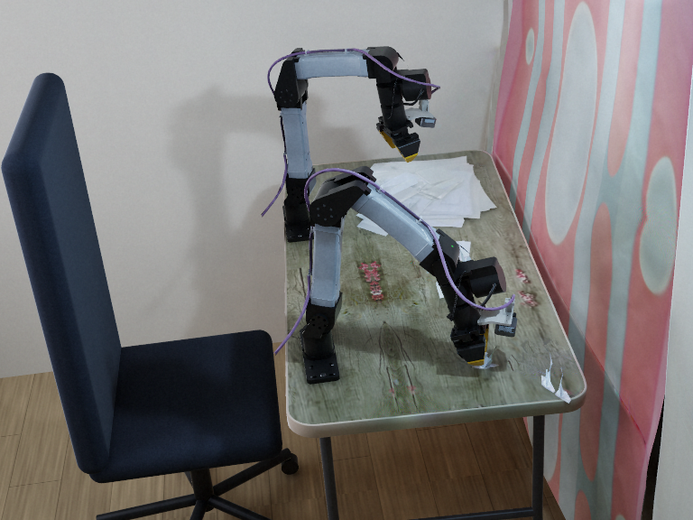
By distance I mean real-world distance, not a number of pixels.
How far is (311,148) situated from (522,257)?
98.1 cm

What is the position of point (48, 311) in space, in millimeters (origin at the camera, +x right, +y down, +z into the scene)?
(-628, 109, 2316)

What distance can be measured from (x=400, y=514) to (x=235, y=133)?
4.085 ft

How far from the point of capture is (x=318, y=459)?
10.472 ft

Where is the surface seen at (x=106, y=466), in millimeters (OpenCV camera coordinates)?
(-557, 480, 2552)

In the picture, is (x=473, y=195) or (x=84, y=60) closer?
(x=473, y=195)

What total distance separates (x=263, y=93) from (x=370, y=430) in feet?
4.720

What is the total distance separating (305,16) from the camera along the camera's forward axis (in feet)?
10.462

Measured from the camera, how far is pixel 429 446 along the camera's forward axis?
320.1 centimetres

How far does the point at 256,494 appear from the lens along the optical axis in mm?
3082

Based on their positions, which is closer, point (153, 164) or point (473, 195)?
point (473, 195)

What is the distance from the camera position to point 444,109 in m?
3.382

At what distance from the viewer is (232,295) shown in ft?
11.893

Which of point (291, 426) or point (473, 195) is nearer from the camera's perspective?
point (291, 426)

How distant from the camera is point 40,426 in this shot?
3.432 meters

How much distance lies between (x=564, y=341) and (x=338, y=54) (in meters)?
0.874

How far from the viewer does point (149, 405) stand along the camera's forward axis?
271.4 centimetres
